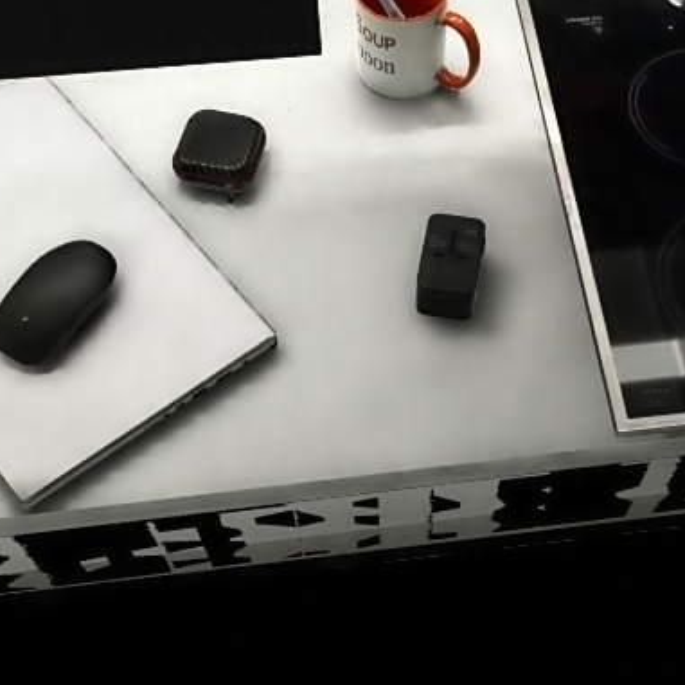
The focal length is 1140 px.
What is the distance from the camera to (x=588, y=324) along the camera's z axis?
925 millimetres

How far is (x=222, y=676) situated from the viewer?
44.85 inches

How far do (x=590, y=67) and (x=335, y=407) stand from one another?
0.42 metres

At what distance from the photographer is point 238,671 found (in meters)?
1.13

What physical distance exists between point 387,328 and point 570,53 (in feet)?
1.13

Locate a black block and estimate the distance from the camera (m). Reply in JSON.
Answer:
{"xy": [444, 245], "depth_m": 0.921}

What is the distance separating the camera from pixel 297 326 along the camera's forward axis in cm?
93.6

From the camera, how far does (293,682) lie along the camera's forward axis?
1.19 m

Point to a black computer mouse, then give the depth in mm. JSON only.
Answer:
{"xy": [35, 315], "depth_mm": 895}

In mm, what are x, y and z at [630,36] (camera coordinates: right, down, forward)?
(273, -289, 1077)

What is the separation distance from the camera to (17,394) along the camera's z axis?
0.89 meters

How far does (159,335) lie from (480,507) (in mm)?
289

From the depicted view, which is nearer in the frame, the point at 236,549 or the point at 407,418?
the point at 236,549

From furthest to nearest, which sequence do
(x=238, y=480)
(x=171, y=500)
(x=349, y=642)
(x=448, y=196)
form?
(x=349, y=642) > (x=448, y=196) > (x=238, y=480) > (x=171, y=500)

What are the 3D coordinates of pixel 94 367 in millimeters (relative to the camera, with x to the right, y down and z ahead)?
(-191, 20, 900)

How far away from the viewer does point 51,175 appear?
1.00 meters

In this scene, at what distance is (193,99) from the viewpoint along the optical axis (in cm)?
106.5

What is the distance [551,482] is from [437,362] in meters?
0.18

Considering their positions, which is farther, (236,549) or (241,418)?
(241,418)
